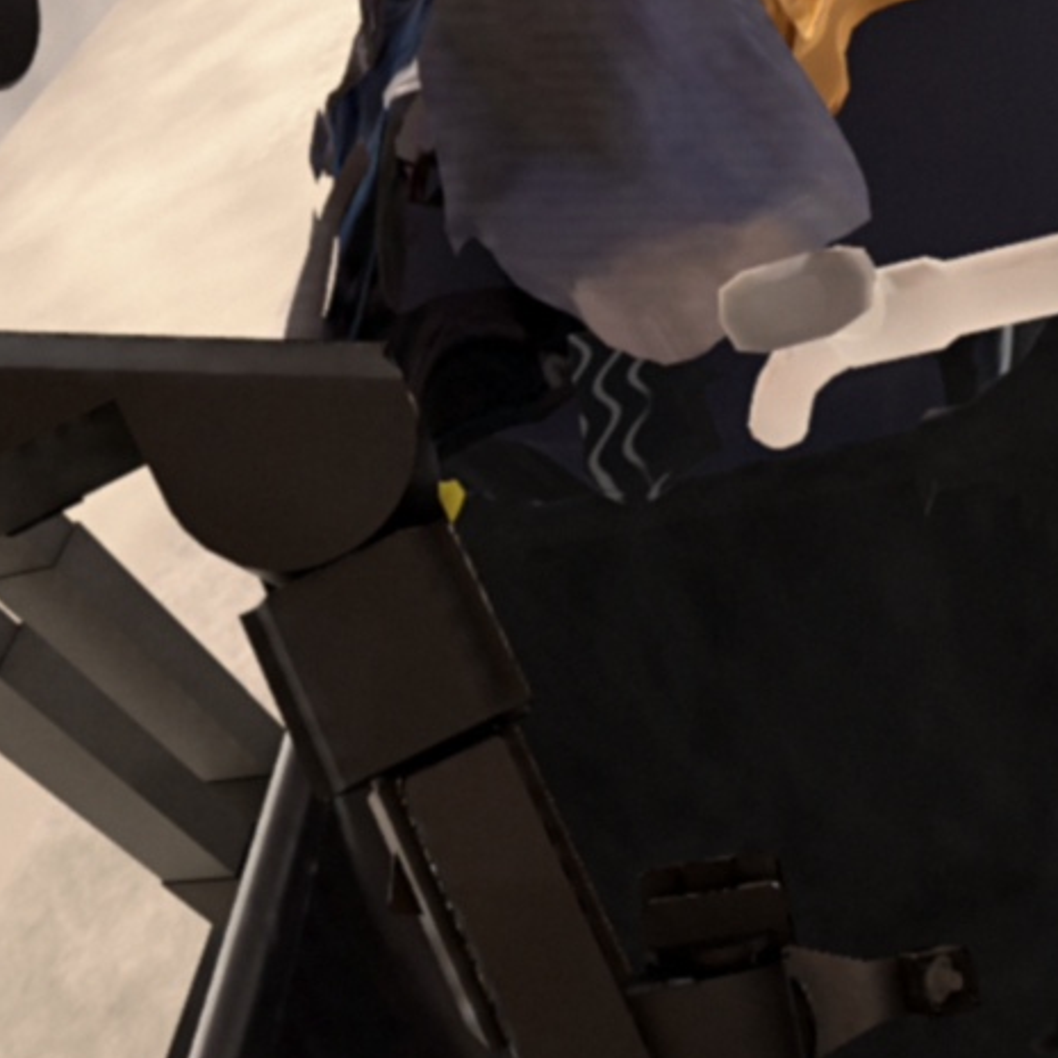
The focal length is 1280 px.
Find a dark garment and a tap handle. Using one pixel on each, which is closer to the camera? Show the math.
Dark garment: at (590, 203), depth ≈ 57.4 cm
Tap handle: at (806, 308), depth ≈ 26.0 cm
Comparison: 26.0 < 57.4
Closer to the camera: tap handle
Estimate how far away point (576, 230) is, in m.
0.563
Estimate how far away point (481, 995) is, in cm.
45.0
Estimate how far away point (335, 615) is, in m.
0.471
